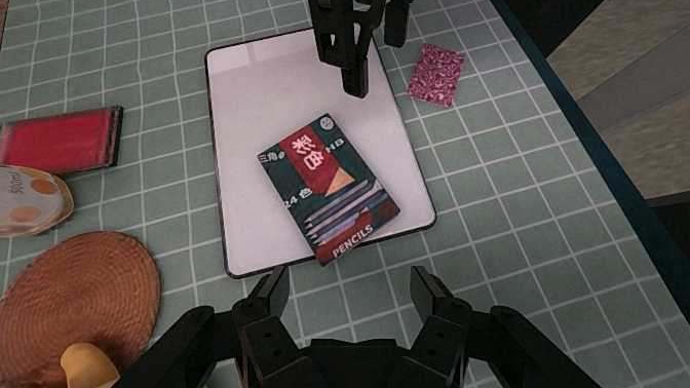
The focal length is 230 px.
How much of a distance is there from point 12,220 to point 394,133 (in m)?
0.380

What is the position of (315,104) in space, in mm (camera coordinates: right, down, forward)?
(-36, -111, 280)

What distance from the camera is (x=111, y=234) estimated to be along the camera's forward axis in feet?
0.810

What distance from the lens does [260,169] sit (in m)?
0.261

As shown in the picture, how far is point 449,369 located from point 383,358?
20mm

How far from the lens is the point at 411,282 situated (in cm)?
15.1

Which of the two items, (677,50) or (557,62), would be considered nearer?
(677,50)

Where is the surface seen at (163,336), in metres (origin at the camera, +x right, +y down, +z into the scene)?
(-0.066, 0.051, 0.088)

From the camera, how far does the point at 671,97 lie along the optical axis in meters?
0.366

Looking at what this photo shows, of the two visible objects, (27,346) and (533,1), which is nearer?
(27,346)

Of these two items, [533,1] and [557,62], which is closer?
[533,1]

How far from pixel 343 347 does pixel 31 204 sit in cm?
32.9

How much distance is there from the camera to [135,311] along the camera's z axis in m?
0.229

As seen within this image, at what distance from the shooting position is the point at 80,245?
245mm

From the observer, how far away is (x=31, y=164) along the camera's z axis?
26.6 centimetres

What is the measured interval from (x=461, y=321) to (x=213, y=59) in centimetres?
37.8

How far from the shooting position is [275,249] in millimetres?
240

